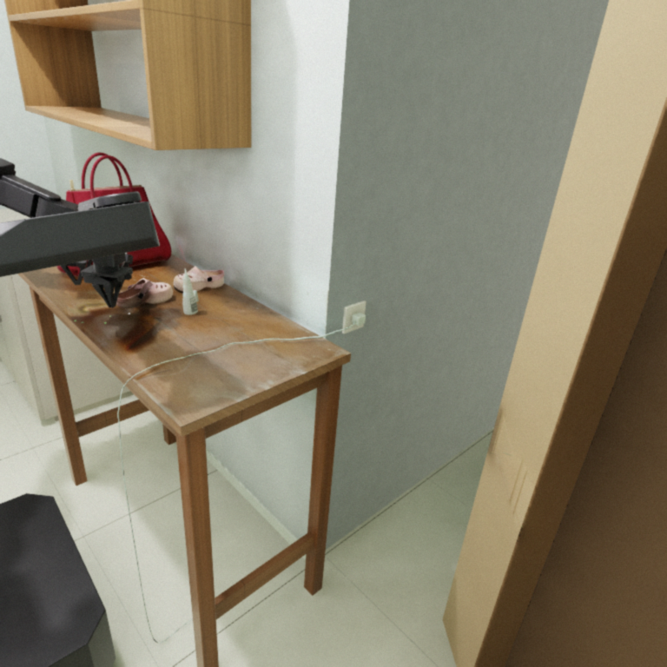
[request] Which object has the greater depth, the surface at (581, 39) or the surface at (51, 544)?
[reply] the surface at (581, 39)
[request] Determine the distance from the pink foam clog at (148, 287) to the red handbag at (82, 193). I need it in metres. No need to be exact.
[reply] about 0.4 m
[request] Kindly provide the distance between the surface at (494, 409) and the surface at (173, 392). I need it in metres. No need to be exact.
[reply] about 1.8 m
